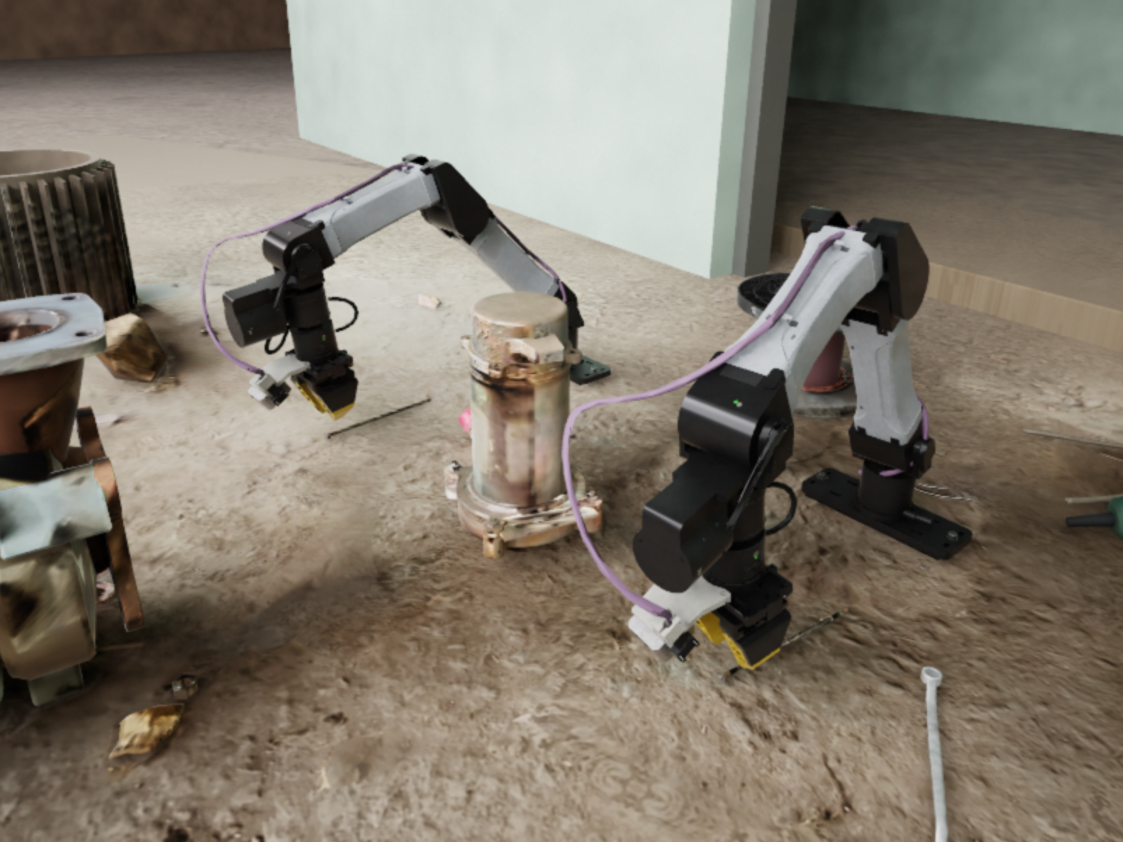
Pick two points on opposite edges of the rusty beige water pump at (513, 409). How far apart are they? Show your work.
Real size ≈ 28.1 cm
Edges: (510, 550), (516, 291)
Apparent size = √((516 − 510)² + (550 − 291)²) = 259 px
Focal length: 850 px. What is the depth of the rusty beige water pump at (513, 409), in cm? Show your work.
Depth = focal length × real size ÷ apparent size = 850 × 28.1 ÷ 259 = 92.2 cm
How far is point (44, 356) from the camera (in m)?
0.651
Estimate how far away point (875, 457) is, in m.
0.992
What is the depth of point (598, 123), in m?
2.181
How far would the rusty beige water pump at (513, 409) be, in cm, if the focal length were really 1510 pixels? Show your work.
Depth = focal length × real size ÷ apparent size = 1510 × 28.1 ÷ 259 = 163.8 cm
